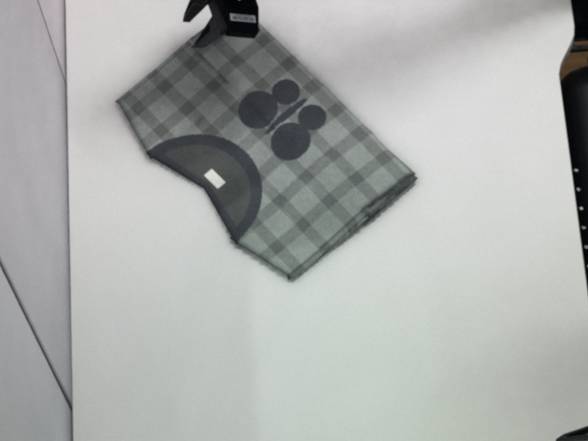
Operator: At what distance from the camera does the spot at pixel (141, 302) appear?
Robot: about 2.17m
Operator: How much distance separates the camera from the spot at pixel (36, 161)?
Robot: about 2.00m
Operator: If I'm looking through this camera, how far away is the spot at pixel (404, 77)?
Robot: about 2.26m
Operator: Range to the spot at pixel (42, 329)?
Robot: about 1.95m
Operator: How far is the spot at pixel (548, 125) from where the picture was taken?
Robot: about 2.23m
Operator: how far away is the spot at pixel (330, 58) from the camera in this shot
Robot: about 2.28m
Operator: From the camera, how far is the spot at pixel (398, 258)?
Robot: about 2.17m
